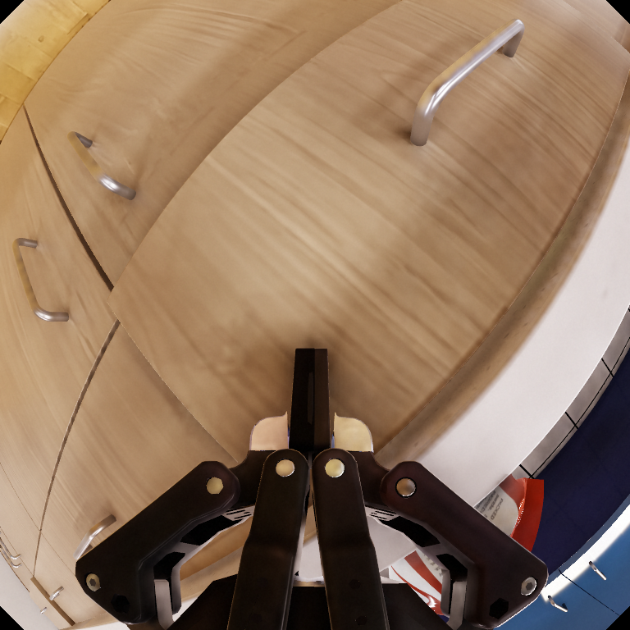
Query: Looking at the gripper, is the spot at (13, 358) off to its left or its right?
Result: For the spot at (13, 358), it's left.
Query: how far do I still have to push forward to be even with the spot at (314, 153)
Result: Approx. 66 mm.
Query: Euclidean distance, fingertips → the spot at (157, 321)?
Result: Looks like 80 mm.
